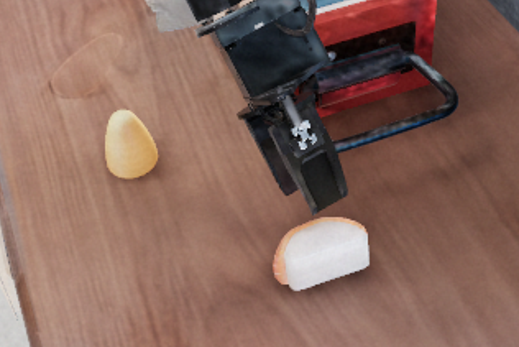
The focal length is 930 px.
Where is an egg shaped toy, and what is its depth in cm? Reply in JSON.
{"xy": [122, 130], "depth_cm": 59.1}
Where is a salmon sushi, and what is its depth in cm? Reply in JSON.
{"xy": [303, 250], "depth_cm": 52.2}
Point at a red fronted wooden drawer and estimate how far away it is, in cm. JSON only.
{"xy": [367, 35], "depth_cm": 59.1}
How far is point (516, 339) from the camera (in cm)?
50.7
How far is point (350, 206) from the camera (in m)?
0.580
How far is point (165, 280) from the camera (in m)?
0.556
